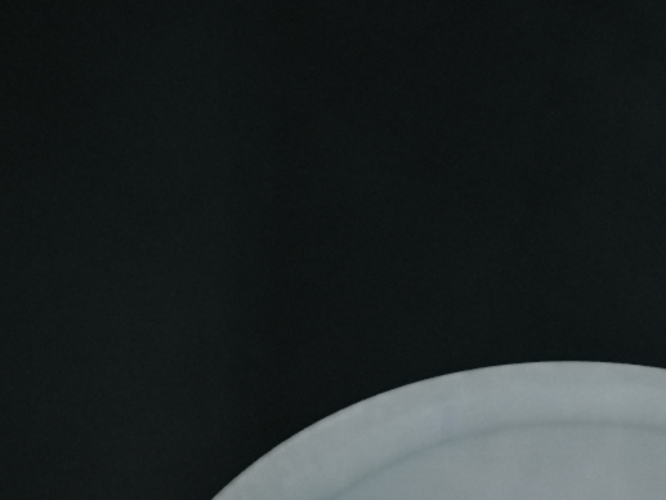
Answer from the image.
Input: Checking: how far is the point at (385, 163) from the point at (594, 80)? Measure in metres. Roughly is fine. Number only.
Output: 0.03
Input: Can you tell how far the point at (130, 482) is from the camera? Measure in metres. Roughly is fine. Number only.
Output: 0.18
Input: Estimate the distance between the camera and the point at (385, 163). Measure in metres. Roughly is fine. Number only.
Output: 0.16
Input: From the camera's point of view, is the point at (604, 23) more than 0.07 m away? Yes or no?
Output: Yes.
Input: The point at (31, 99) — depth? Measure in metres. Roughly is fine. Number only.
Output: 0.16
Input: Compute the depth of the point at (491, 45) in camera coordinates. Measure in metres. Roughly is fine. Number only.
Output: 0.15
